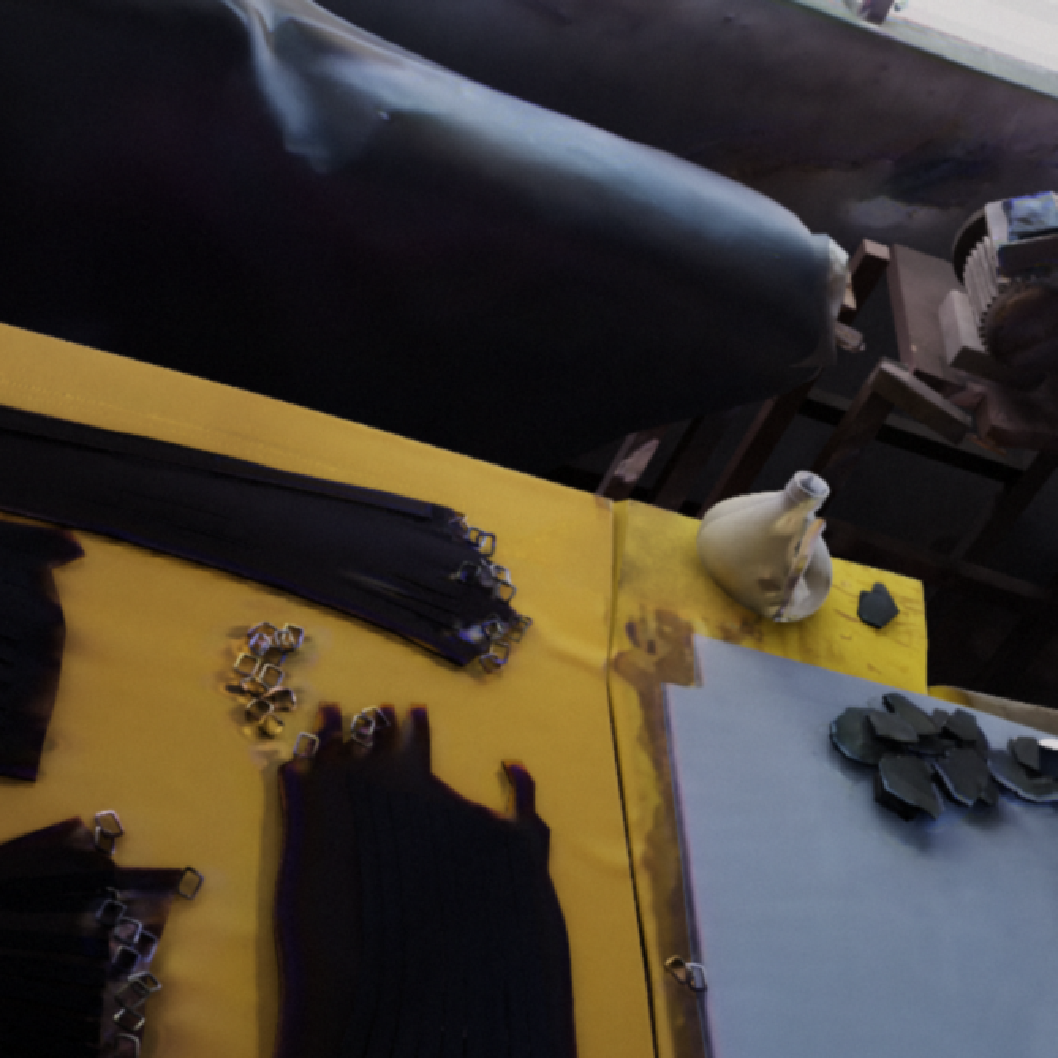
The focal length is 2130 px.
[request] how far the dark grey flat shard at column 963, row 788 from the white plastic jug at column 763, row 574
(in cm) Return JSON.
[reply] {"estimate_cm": 31}
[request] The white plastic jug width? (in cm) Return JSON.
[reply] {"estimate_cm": 14}
